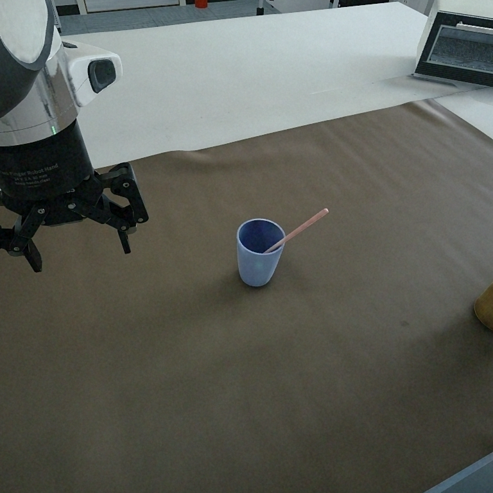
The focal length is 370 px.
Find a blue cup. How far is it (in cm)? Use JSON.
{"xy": [260, 241], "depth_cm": 66.1}
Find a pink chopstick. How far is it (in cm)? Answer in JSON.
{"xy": [296, 231], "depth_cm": 55.6}
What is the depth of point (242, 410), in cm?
52.6
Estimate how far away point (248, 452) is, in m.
0.49
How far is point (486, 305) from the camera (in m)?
0.62
